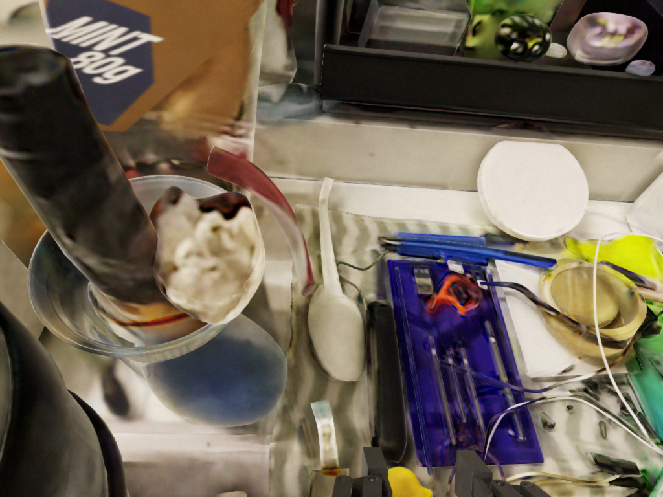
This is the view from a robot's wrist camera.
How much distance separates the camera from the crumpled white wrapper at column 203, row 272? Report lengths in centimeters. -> 16 cm
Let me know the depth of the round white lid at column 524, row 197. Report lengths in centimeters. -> 32 cm
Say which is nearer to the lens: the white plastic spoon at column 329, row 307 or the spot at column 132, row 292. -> The spot at column 132, row 292
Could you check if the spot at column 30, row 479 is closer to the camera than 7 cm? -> No
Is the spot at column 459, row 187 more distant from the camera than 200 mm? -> Yes
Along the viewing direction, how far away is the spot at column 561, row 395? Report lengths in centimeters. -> 26 cm
